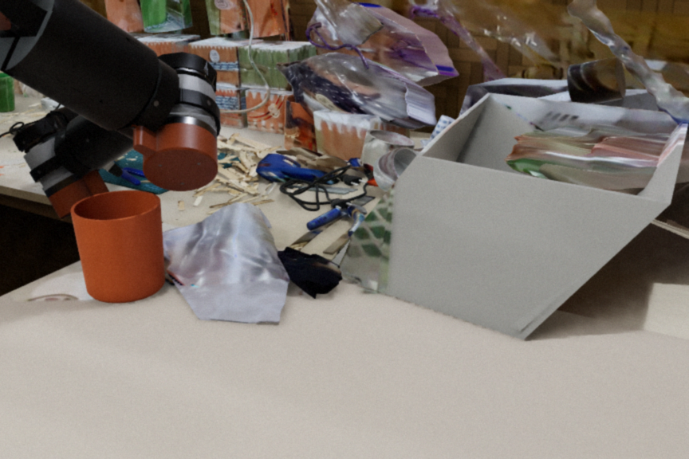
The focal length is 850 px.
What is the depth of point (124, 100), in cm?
92.5
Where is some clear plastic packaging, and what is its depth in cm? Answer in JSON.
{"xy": [382, 98], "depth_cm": 146.2}
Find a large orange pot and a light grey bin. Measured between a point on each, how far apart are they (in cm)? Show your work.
Large orange pot: at (110, 231), depth ≈ 98.4 cm
Light grey bin: at (518, 246), depth ≈ 94.1 cm
Gap in the image plane ≈ 46.2 cm
Depth gap = 98.4 - 94.1 = 4.3 cm
Straight-line distance = √(gap in the image plane² + depth gap²) = √(46.2² + 4.3²) = 46.4 cm
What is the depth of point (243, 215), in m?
1.198
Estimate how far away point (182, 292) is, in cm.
103.5
